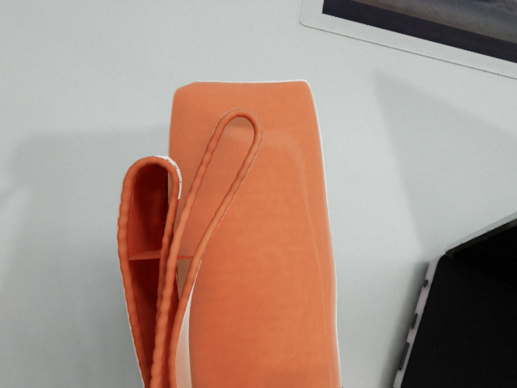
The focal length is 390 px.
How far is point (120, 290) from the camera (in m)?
0.206
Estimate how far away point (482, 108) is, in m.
0.273
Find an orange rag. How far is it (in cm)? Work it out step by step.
Location: (245, 249)
Opposite edges: (117, 241), (331, 231)
Size in pixels = sqrt((331 - 117)^2 + (241 - 231)^2) = 214 px
Actual size ≈ 5.3 cm
Depth = focal length * actual size / size in pixels = 390 * 5.3 / 214 = 9.7 cm
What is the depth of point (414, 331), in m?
0.210
